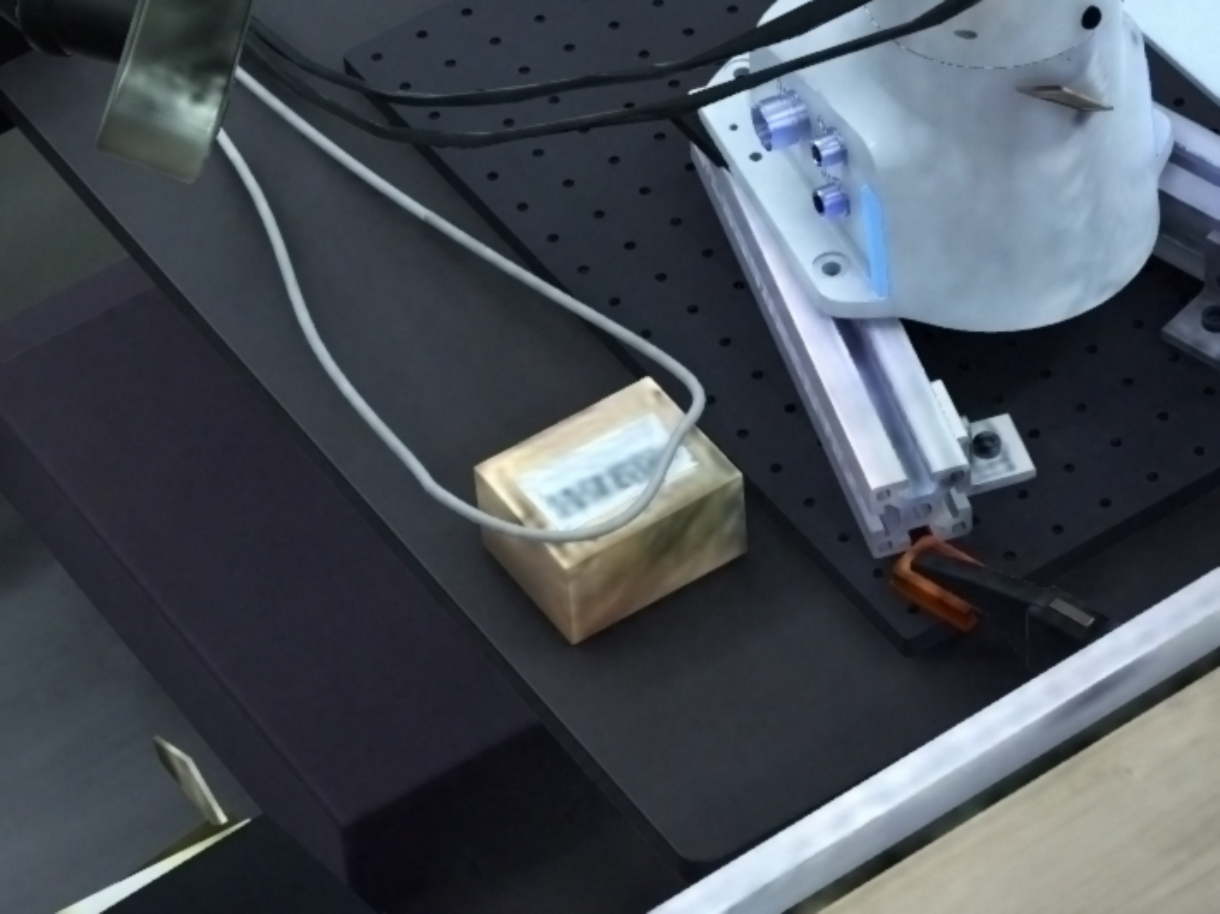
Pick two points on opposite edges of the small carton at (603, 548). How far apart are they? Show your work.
Real size ≈ 10.6 cm
Edges: (522, 587), (743, 482)
Apparent size = √((743 − 522)² + (587 − 482)²) = 245 px
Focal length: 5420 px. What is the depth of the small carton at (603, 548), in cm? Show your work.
Distance from the camera = focal length × real size / apparent size = 5420 × 10.6 / 245 = 234.5 cm
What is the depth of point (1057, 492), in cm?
234.2
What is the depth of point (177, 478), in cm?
311.2
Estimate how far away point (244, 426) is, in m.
3.13
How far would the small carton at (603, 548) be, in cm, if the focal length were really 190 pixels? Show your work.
Distance from the camera = focal length × real size / apparent size = 190 × 10.6 / 245 = 8.2 cm
